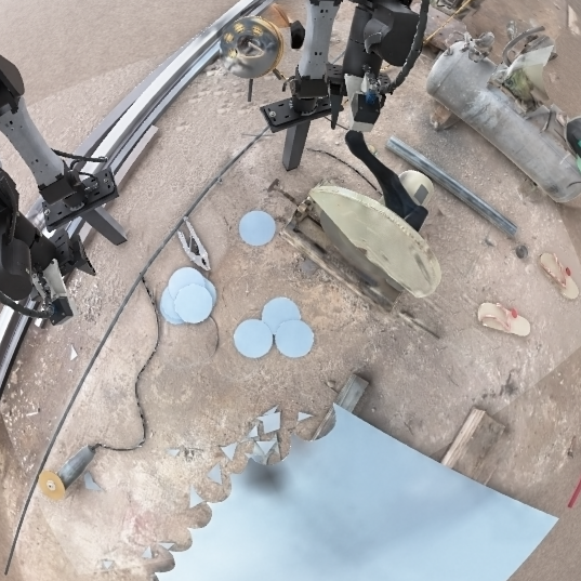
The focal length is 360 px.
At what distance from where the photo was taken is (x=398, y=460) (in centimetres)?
97.9

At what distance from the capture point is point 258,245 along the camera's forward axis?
1123 mm

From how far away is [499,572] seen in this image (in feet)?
3.033

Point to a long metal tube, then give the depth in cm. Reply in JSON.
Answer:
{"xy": [129, 163], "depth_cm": 108.9}

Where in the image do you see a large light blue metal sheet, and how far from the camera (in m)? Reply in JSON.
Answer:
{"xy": [308, 558], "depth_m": 0.902}

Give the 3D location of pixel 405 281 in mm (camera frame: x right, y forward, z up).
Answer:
(279, 847, 19)

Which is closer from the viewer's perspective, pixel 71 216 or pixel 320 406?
pixel 71 216

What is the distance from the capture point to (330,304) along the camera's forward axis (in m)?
1.117

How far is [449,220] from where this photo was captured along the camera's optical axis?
121.0 centimetres

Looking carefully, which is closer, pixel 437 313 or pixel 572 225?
pixel 437 313

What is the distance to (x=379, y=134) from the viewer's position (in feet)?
4.063

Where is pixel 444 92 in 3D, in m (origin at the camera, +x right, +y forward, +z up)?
(0.556, 1.100, 0.732)

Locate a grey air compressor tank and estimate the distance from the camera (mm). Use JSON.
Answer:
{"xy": [536, 139], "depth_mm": 1010}

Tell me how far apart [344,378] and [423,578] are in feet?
2.634

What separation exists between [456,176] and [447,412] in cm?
88.7

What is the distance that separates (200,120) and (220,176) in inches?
10.04

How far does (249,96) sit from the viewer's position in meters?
1.188

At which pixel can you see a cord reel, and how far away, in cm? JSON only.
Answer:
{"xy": [263, 39], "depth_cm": 101.2}

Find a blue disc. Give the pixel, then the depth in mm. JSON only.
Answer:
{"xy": [293, 338], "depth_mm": 1086}

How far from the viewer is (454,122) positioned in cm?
129.3

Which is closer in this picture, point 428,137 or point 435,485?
point 435,485

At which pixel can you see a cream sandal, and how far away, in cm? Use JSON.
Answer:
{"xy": [560, 275], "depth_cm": 121.3}

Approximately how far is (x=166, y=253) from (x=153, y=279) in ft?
0.299
